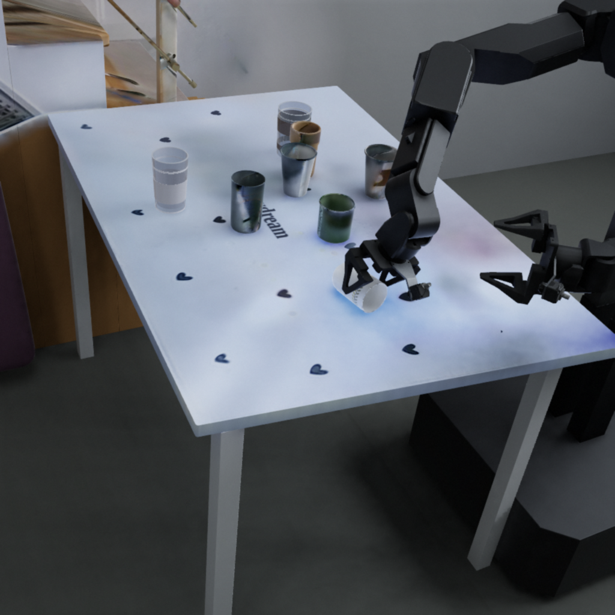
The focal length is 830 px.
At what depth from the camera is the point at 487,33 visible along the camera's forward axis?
153.7 cm

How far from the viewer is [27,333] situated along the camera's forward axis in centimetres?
225.7

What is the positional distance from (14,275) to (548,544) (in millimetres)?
1457

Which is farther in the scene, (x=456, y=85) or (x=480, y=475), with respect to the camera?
(x=480, y=475)

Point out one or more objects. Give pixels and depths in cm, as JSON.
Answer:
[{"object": "silver metal tumbler", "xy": [291, 166], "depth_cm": 178.9}, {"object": "dark gray cup", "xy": [248, 194], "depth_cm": 164.5}, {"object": "green cup", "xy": [341, 208], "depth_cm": 172.8}, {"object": "clear plastic cup", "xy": [163, 165], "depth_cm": 166.4}]

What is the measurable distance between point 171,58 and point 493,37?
3.079 feet

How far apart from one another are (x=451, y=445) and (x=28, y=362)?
117.6 cm

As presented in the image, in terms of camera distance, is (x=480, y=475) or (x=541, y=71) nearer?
(x=541, y=71)

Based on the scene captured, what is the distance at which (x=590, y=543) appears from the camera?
182.1 centimetres

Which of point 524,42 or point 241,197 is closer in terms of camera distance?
point 524,42

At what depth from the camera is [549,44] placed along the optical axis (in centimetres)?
154.3

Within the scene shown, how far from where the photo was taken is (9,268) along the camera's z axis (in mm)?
2114

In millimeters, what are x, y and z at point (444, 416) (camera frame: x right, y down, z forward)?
(342, 273, 2070)

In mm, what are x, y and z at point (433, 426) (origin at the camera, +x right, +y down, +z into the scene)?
(325, 306, 2124)

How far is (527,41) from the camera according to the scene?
1536 millimetres

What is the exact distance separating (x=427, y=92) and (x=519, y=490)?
0.951 meters

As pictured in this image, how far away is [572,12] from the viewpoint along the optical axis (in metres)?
1.578

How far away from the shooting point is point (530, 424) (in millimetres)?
1691
